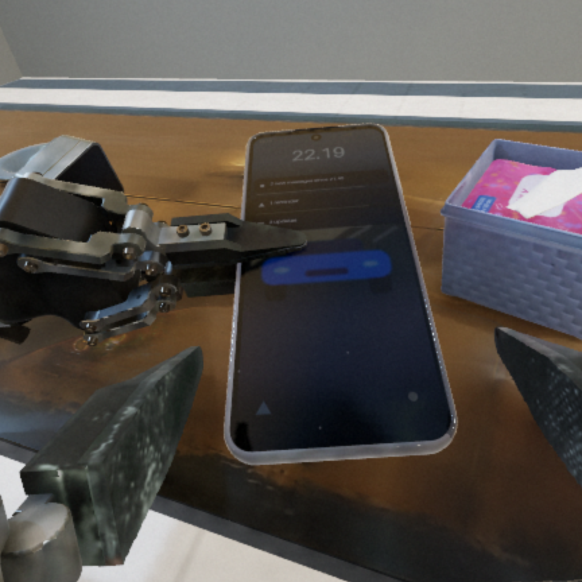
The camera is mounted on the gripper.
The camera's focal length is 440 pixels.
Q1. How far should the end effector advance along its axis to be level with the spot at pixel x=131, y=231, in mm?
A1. around 47 mm

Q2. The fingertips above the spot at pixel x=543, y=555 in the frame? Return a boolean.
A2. true

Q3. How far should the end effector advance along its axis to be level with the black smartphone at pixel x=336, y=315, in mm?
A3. around 37 mm

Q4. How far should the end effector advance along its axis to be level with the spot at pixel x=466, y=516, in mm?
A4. around 70 mm

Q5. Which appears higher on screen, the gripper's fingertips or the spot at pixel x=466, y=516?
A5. the gripper's fingertips

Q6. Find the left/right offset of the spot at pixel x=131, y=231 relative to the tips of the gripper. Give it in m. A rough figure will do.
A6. left: 0.09 m

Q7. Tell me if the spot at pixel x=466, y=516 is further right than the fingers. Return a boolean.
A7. true

